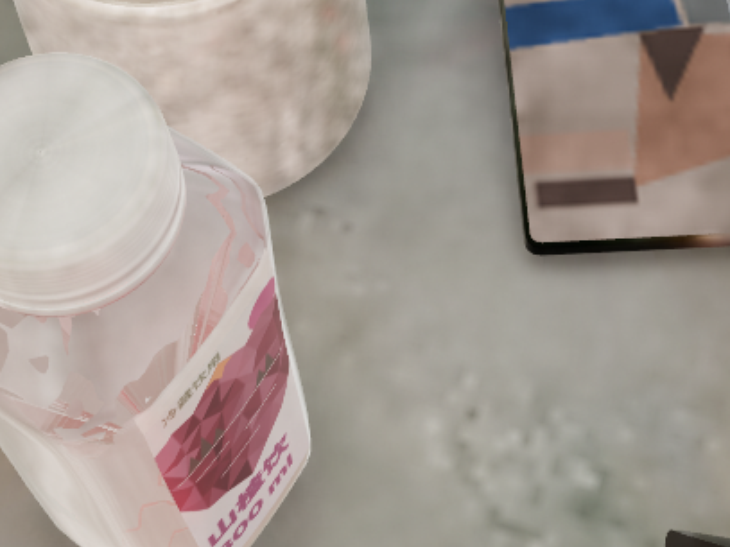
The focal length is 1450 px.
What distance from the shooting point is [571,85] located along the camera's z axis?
0.412m

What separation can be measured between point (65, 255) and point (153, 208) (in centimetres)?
1.6

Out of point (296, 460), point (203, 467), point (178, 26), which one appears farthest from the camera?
point (296, 460)

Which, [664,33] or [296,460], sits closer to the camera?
[296,460]

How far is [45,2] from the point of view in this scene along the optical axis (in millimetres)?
333

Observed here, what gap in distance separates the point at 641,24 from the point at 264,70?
0.125 metres

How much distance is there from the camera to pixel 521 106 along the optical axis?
0.410 meters

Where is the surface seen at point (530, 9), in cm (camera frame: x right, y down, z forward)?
(4.7, -7.6, 42.4)

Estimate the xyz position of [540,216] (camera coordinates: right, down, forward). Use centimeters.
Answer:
(4.6, -1.6, 39.5)

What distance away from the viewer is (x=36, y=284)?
0.226 meters

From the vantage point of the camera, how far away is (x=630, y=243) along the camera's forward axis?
391 mm

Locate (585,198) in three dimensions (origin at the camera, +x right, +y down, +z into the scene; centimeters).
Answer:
(5.8, -2.0, 39.7)

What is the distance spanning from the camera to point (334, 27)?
362 mm

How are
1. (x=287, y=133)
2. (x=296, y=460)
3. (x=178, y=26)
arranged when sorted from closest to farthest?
(x=178, y=26) → (x=296, y=460) → (x=287, y=133)

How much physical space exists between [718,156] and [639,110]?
24mm

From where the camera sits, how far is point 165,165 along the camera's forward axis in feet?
0.754

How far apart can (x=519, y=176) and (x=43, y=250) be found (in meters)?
0.203

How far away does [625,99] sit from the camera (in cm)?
41.0

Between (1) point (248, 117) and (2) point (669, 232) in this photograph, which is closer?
(1) point (248, 117)

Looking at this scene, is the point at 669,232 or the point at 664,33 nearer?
the point at 669,232

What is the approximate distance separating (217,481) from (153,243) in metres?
0.090

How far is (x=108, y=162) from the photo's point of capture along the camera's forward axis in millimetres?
228
